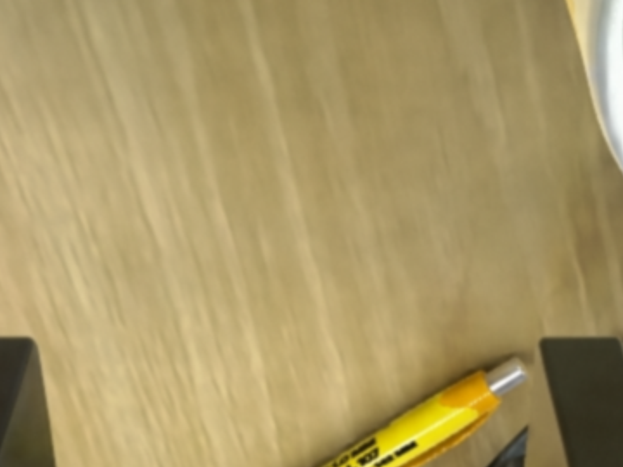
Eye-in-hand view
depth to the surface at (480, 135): 12.0 in
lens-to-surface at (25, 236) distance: 12.3 in
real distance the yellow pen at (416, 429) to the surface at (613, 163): 3.3 in
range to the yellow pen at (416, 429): 13.2 in
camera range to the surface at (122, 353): 13.0 in
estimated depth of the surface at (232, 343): 13.0 in
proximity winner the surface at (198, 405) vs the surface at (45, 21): the surface at (45, 21)
